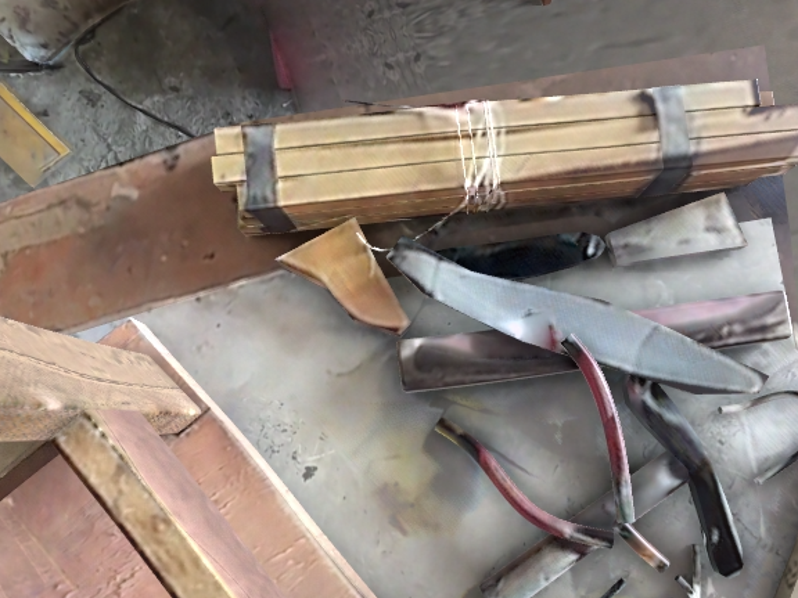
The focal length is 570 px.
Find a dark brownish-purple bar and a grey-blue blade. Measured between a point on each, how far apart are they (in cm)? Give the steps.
Dark brownish-purple bar: pixel (500, 357), depth ≈ 32.9 cm
Grey-blue blade: pixel (614, 328), depth ≈ 33.0 cm
Gap in the image plane ≈ 6.8 cm
Depth gap = 33.0 - 32.9 = 0.1 cm
Total distance = sqrt(gap in the image plane^2 + depth gap^2) = sqrt(6.8^2 + 0.1^2) = 6.8 cm
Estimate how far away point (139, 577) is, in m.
0.316
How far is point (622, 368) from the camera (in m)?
0.328
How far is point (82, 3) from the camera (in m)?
1.195
